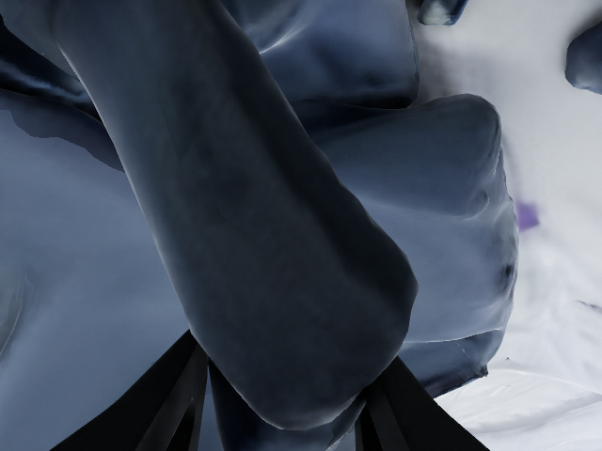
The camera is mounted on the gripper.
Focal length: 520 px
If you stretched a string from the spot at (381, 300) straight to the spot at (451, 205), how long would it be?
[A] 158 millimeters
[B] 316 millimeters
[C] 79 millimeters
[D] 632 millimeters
[B] 316 millimeters
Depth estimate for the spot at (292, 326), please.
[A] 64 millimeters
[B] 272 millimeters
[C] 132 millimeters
[A] 64 millimeters
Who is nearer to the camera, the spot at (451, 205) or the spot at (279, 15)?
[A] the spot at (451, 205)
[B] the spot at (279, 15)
[B] the spot at (279, 15)
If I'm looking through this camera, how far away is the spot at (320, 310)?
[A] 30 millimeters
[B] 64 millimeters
[B] 64 millimeters
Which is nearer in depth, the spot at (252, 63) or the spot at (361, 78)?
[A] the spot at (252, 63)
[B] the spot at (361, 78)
[A] the spot at (252, 63)
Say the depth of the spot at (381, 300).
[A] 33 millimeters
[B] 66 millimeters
[B] 66 millimeters
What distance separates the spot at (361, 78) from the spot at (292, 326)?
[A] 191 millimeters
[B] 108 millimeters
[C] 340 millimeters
[C] 340 millimeters
